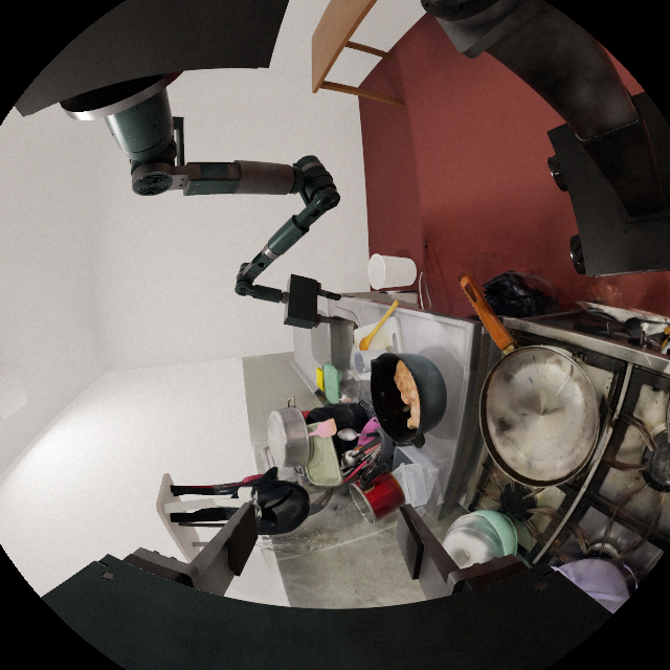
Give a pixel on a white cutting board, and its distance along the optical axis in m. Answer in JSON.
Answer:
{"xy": [382, 341], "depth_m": 0.805}

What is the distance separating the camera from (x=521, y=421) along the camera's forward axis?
0.424 metres

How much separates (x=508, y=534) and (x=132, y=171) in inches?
37.41

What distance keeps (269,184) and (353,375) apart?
3.194ft

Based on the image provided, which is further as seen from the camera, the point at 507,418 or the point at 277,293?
the point at 277,293

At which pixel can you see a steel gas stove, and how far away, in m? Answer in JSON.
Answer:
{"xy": [632, 348], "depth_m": 0.231}

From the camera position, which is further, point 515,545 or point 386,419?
point 386,419

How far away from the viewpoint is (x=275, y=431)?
32.56 inches

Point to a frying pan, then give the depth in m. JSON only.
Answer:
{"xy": [538, 433], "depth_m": 0.384}

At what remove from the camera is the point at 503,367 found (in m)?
0.455

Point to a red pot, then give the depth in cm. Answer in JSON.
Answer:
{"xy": [383, 490], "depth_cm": 60.1}

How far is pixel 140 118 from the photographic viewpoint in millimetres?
196

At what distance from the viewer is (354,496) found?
0.689m

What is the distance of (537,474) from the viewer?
364 mm

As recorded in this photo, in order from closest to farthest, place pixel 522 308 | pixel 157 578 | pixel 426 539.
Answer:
1. pixel 157 578
2. pixel 426 539
3. pixel 522 308

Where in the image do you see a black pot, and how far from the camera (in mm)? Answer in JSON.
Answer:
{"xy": [434, 382], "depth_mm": 535}

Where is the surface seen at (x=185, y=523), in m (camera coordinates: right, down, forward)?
(-0.340, 0.431, 0.450)

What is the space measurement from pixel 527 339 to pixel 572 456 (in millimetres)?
236

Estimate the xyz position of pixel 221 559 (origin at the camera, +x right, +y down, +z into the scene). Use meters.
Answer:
(-0.048, 0.094, 0.080)

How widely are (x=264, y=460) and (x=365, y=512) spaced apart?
42.9cm

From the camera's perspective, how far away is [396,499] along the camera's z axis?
0.594m

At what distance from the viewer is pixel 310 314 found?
74.3cm
